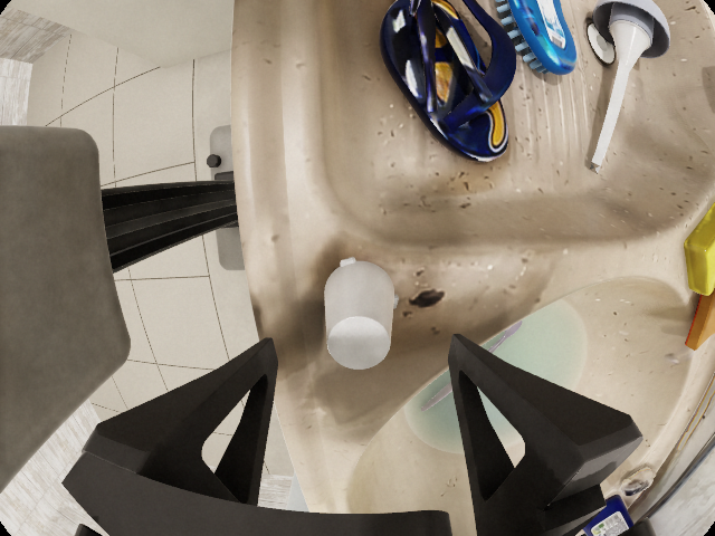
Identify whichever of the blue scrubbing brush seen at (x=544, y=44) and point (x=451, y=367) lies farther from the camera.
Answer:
Between the blue scrubbing brush seen at (x=544, y=44) and point (x=451, y=367), the greater distance from the camera belongs to the blue scrubbing brush seen at (x=544, y=44).
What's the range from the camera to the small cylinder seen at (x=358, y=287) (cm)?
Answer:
Relative to the camera, the small cylinder seen at (x=358, y=287) sits at a depth of 12.8 cm.
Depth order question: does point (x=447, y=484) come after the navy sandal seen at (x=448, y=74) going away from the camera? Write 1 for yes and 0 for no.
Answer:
1
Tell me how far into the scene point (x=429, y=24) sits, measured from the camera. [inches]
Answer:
Point (x=429, y=24) appears at a camera distance of 5.2 in.
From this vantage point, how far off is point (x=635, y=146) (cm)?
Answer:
The depth of point (x=635, y=146) is 22.9 cm.
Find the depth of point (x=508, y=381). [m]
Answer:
Relative to the camera, point (x=508, y=381) sits at a depth of 0.066 m.
